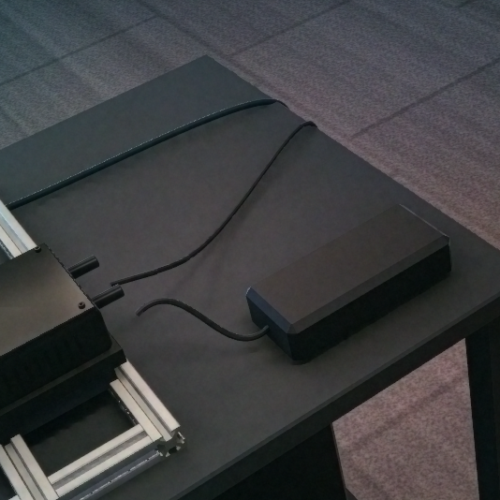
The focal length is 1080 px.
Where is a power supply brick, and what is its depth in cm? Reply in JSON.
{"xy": [385, 248], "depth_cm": 75.8}
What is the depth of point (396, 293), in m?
0.751
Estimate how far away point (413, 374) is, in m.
1.692
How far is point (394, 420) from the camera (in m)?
1.624
